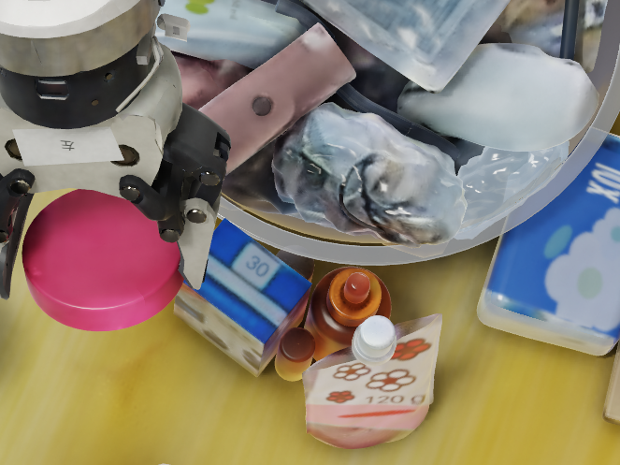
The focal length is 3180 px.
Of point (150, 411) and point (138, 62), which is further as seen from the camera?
point (150, 411)

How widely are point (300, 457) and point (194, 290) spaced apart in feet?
0.356

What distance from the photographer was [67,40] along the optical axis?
1120 millimetres

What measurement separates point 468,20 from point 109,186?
302mm

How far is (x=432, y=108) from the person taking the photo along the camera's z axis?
4.822ft

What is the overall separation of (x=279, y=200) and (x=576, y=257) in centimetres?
14.4

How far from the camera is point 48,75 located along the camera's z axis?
1.133m

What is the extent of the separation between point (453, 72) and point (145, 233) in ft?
0.784

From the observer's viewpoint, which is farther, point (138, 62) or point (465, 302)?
point (465, 302)

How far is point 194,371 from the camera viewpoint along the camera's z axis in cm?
151.3

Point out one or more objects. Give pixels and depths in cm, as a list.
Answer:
- pink snap case (251,118): 144.7 cm
- spouted pouch (353,409): 145.5 cm
- crumpled packet (357,167): 143.8 cm

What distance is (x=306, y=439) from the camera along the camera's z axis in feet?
4.948

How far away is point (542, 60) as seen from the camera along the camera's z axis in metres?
1.470

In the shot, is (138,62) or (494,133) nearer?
(138,62)

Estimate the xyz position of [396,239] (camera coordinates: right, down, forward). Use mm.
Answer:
(39, 3, 1450)

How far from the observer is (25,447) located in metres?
1.498

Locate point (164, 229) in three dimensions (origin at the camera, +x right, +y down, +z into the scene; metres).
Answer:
(-0.056, -0.001, 1.223)

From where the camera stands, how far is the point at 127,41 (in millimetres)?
1135
